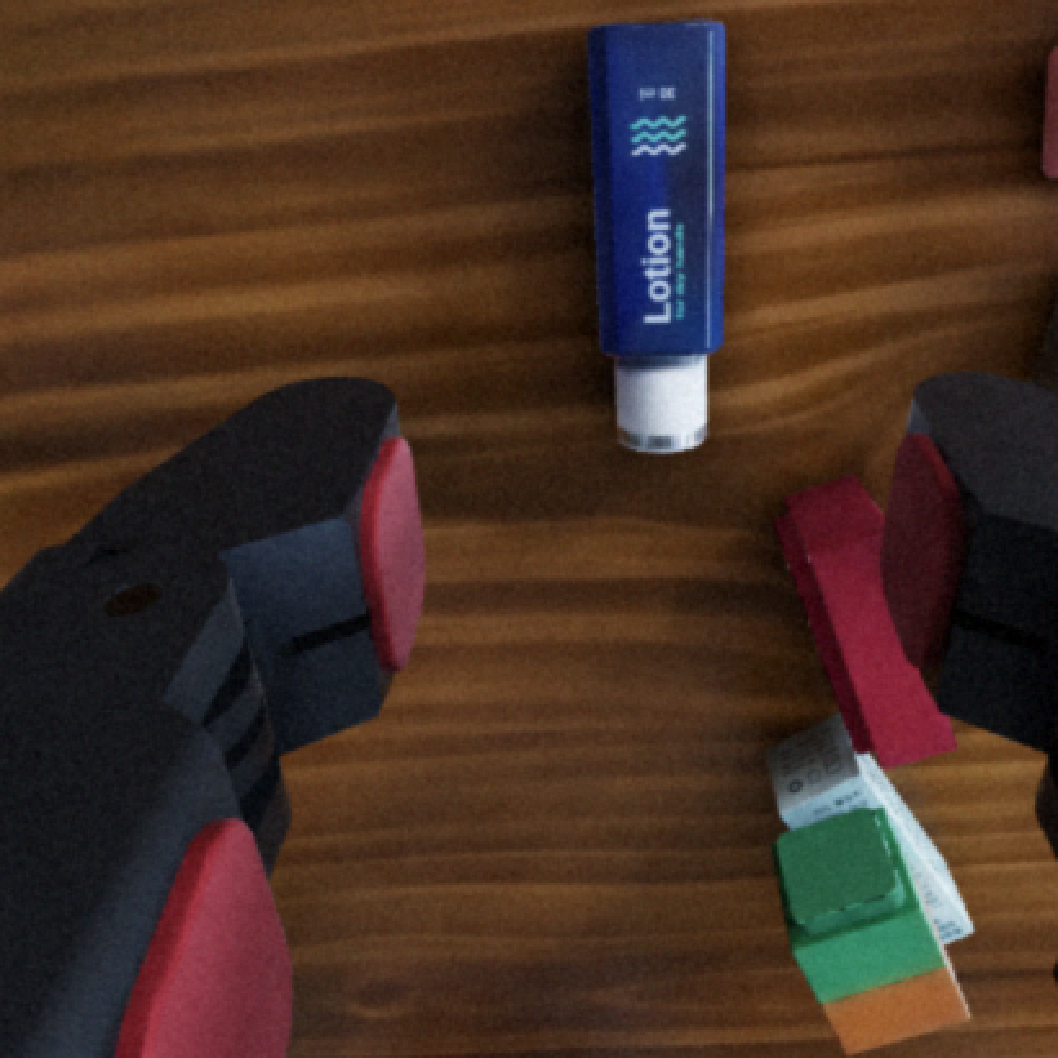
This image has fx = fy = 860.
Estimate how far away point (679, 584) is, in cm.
23.1
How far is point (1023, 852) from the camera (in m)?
0.261
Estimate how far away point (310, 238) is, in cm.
20.0
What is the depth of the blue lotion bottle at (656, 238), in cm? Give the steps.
Real span ≈ 6.6 cm
Opposite edges: (656, 21), (656, 356)
Span in pixels = 356 − 21 = 335 px
Depth = focal length × real span / span in pixels = 860 × 6.6 / 335 = 16.9 cm
